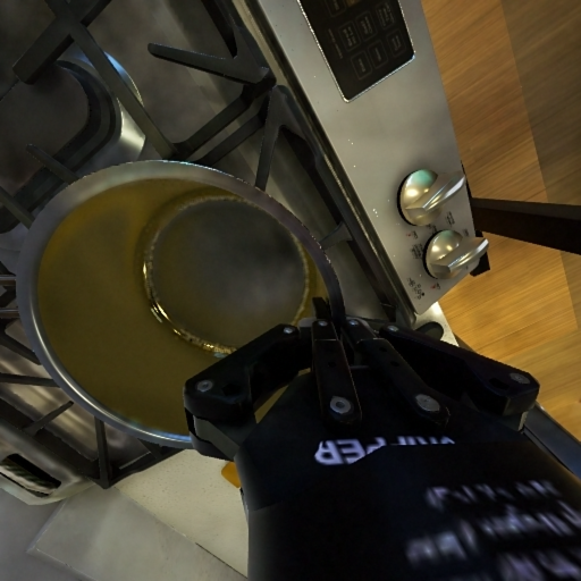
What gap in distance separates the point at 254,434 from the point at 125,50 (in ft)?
1.189

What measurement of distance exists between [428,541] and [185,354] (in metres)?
0.232

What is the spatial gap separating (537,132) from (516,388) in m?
1.502

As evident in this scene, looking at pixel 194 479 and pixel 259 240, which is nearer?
pixel 259 240

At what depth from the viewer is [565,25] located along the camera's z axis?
902 mm

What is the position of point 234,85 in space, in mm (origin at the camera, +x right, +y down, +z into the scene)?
(-55, -202, 244)

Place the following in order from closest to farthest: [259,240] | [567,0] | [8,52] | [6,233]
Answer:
[259,240], [8,52], [6,233], [567,0]

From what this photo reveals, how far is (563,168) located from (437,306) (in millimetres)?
1371

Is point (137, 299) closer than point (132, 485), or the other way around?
point (137, 299)

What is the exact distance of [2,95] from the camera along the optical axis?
0.847ft

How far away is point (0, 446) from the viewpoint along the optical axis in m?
0.330

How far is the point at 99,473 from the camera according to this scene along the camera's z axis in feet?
1.234

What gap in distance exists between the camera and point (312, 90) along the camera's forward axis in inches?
8.16

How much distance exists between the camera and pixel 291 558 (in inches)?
1.46

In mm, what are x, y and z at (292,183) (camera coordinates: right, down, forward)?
(2, -120, 278)

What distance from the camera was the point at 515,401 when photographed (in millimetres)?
82

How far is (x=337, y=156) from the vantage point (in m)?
0.224
